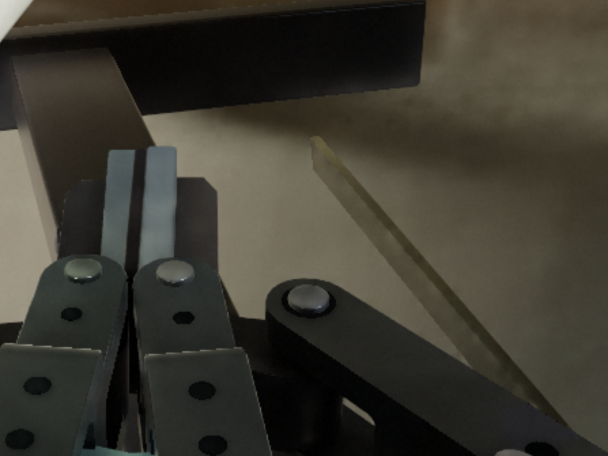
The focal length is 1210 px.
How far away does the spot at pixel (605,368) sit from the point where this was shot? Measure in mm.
1429 mm.
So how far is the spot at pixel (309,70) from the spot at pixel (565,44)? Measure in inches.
12.6 in.
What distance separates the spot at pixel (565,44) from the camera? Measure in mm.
1208 mm.
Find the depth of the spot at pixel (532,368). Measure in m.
1.395 m.
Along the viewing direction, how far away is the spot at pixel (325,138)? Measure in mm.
1174 mm.
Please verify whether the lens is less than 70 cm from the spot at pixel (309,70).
No.
